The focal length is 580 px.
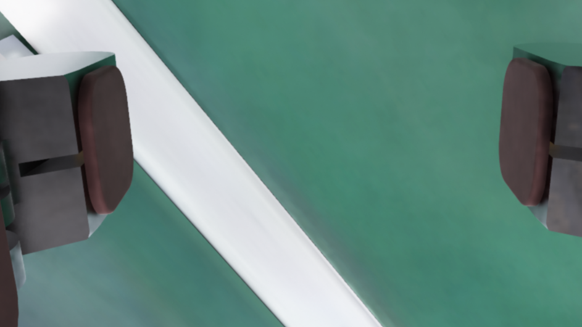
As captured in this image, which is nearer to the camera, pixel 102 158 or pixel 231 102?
pixel 102 158

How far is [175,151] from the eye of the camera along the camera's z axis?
27.9 cm

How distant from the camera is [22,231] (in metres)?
0.111

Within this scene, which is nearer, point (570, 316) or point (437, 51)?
point (437, 51)

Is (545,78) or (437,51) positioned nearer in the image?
(545,78)

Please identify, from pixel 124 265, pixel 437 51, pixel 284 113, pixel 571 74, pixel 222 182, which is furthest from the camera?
pixel 124 265

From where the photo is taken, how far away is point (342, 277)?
292 mm

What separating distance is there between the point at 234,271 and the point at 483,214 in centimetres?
13.5

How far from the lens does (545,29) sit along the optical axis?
0.684ft

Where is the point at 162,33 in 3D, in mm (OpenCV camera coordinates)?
(-55, -55, 250)

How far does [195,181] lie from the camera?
28.5cm

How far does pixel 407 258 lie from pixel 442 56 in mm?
102

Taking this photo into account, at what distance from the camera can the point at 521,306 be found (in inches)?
10.75

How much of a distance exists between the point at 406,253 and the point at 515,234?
0.051 metres

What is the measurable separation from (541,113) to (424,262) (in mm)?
174

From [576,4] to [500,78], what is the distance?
0.037 metres

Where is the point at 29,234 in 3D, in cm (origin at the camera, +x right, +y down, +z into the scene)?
(-4.9, 1.3, 11.2)

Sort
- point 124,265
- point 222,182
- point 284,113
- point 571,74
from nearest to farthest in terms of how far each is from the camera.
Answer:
point 571,74 < point 284,113 < point 222,182 < point 124,265

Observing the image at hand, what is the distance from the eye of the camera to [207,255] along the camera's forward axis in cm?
31.3

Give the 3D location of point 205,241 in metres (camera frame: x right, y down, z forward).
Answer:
(-0.045, 0.041, 0.308)

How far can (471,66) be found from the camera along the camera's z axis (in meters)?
0.222

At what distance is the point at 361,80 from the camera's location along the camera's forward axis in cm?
23.7

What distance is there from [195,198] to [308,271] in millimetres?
68
